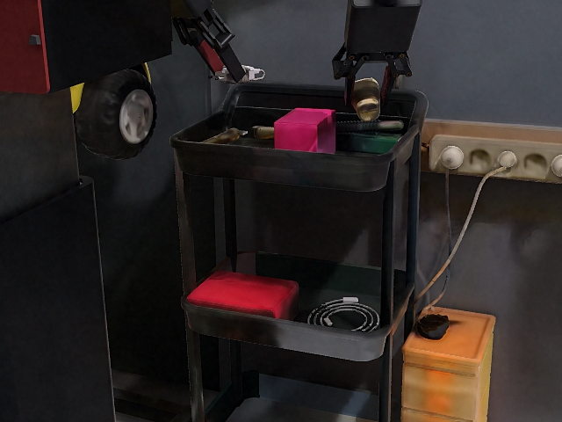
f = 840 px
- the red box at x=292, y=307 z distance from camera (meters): 1.48
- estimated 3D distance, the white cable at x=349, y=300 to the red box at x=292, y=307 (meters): 0.13
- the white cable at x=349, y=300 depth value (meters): 1.55
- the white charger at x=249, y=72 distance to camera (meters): 1.41
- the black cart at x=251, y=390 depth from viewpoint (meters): 1.77
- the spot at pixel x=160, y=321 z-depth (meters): 1.87
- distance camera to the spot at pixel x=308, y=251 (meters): 1.66
